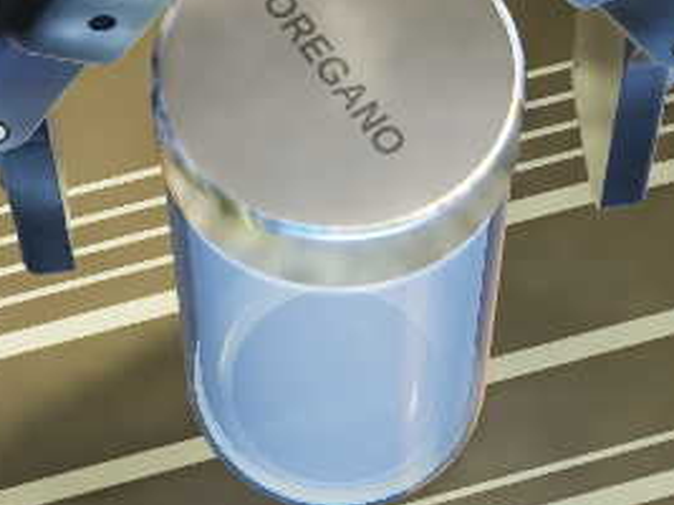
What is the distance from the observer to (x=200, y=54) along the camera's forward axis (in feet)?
1.064

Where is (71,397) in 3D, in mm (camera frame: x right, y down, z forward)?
(-39, 21, 405)

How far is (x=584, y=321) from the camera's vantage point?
0.411 metres

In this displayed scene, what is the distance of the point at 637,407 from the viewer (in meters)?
0.404

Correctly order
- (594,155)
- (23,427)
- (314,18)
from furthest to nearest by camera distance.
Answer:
(23,427) → (594,155) → (314,18)

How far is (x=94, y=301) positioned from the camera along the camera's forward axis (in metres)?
0.412

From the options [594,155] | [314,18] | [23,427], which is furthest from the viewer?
[23,427]

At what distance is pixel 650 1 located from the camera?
30.7 cm

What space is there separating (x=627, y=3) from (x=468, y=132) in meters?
0.026

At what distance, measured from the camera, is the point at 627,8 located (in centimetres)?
30.8

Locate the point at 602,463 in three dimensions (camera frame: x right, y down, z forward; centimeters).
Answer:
(3.8, 3.1, 40.0)

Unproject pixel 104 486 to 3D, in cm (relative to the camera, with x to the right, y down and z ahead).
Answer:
(-3.4, 3.4, 39.9)

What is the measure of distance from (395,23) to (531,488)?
0.318 feet

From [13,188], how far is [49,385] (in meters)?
0.081

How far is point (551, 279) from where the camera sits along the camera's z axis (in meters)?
0.414

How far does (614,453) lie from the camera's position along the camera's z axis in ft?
1.316

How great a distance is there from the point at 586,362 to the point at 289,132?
0.336 ft

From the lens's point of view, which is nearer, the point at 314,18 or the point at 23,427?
the point at 314,18

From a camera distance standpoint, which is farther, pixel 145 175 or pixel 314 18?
pixel 145 175

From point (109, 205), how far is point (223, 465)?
0.152ft

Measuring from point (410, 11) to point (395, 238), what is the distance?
2.9 cm

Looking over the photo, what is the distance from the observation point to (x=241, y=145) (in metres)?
0.319
